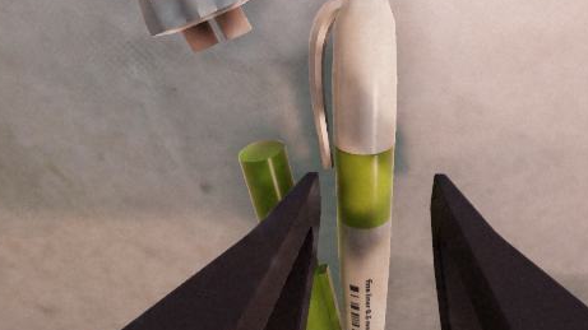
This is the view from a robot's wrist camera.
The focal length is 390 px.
straight-line distance the surface at x=343, y=166 to the surface at x=263, y=232 = 3.5 cm
the surface at x=343, y=166 depth estimate = 10.7 cm
depth at the surface at x=232, y=29 = 9.4 cm
viewer distance to the surface at x=374, y=182 = 10.6 cm
depth difference (the surface at x=269, y=167 farther than the surface at x=263, y=232) = 3.4 cm
depth margin the surface at x=361, y=278 over the surface at x=347, y=45 = 3.5 cm
range the surface at x=361, y=278 to the surface at x=269, y=167 = 4.6 cm
